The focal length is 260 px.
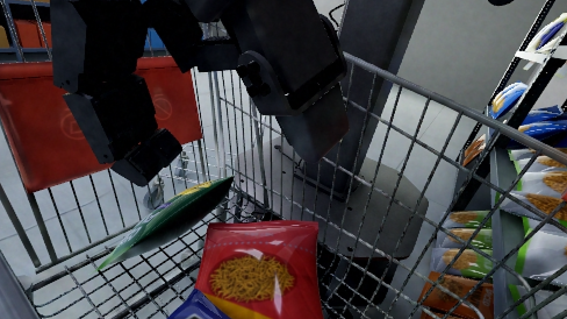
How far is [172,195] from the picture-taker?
1.21m

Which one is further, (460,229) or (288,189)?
(460,229)

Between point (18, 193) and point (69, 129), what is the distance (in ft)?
3.52

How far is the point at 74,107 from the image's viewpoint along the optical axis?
0.510ft

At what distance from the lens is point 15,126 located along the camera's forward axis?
0.30 m

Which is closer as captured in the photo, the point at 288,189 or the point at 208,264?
the point at 208,264

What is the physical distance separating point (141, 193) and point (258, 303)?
3.509ft

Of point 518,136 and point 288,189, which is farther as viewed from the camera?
point 288,189

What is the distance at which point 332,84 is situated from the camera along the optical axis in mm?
92

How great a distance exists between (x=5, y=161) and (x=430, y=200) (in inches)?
88.26

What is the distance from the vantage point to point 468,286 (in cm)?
82.7

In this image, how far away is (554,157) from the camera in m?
0.23

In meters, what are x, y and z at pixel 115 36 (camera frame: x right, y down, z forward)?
(-0.102, -0.074, 0.147)

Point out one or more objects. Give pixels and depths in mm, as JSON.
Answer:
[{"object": "green corn snack packet", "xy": [170, 214], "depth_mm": 349}, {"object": "metal shelf rack", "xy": [546, 65], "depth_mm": 914}]

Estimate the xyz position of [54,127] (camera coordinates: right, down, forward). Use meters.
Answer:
(-0.309, -0.043, 0.329)

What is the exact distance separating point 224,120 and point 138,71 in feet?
5.46

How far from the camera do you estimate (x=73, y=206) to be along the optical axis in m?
1.03

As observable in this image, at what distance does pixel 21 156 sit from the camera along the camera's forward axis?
307mm
